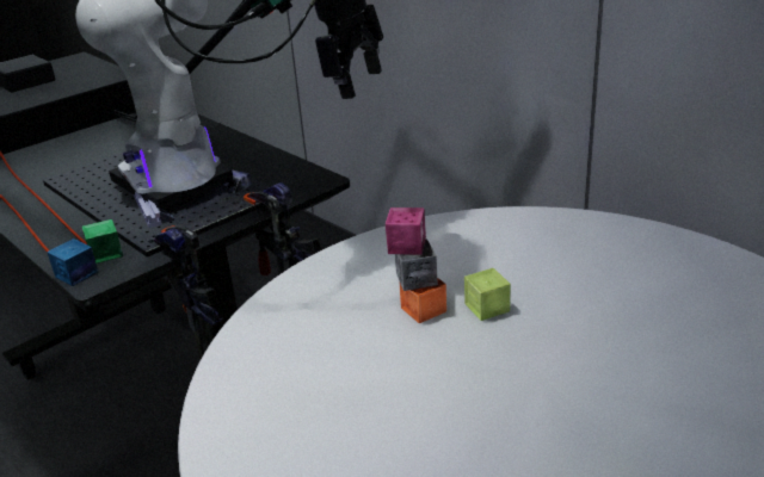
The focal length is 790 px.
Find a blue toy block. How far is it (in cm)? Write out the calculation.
Pixel: (72, 266)
Edges: (53, 272), (92, 252)
Apparent span = √((92 - 53)² + (272 - 252)²) = 44 px
Physical span ≈ 7.9 cm
Distance from the camera = focal length × physical span / apparent span = 790 × 7.9 / 44 = 141.8 cm
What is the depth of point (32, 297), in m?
2.75
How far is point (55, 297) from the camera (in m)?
2.74
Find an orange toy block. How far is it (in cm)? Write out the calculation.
Pixel: (429, 308)
Edges: (401, 303), (446, 298)
Apparent span = √((446 - 401)² + (303 - 298)²) = 45 px
Physical span ≈ 7.4 cm
Distance from the camera = focal length × physical span / apparent span = 790 × 7.4 / 45 = 129.9 cm
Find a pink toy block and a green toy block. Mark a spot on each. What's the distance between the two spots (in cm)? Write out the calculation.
Pink toy block: pixel (406, 234), depth ≈ 119.2 cm
Green toy block: pixel (485, 295), depth ≈ 121.3 cm
Offset in the image plane ≈ 15.3 cm
Depth offset = 121.3 - 119.2 = 2.1 cm
Total distance = √(offset in the image plane² + depth offset²) = √(15.3² + 2.1²) = 15.4 cm
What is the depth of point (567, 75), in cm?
198.0
